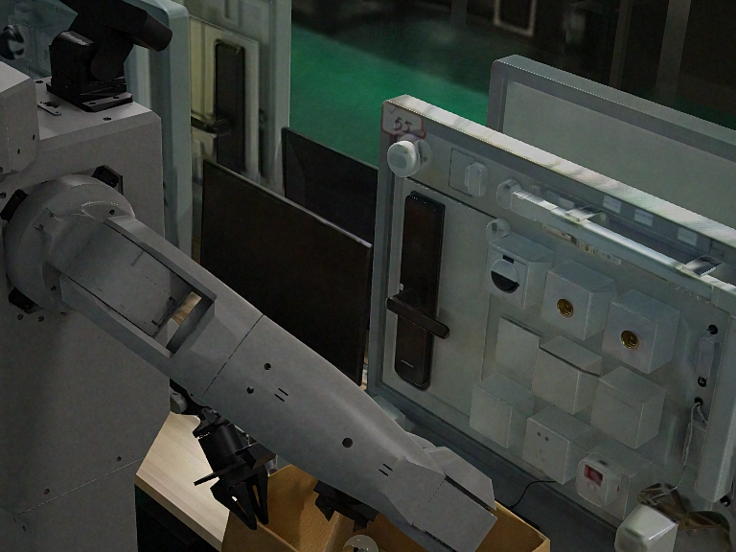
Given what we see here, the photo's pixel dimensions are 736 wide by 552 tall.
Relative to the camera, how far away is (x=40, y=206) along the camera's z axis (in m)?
1.41

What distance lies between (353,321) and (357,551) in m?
0.52

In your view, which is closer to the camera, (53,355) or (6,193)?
(6,193)

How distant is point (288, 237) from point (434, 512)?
124.6 centimetres

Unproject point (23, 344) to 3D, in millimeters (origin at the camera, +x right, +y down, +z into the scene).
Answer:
(-395, 79, 1501)

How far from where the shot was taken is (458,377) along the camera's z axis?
7.647ft

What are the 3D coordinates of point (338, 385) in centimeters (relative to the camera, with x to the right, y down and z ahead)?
(-3.1, 11.6, 137.9)

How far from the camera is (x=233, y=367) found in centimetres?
135.4

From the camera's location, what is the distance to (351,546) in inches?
84.09

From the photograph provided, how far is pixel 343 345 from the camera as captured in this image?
8.324 ft

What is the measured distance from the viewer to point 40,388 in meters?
1.54

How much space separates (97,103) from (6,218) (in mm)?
175

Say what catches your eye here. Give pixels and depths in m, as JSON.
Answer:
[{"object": "bulb socket", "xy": [627, 332], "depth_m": 1.951}, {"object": "black door lock", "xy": [415, 335], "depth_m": 2.348}, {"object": "white wall outlet", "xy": [554, 453], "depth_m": 2.122}]

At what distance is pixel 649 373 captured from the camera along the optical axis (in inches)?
75.81

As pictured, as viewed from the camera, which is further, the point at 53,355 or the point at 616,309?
the point at 616,309

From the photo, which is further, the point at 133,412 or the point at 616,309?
the point at 616,309

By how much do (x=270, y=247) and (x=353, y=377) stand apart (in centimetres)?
31.4

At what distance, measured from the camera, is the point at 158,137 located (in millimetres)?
1522
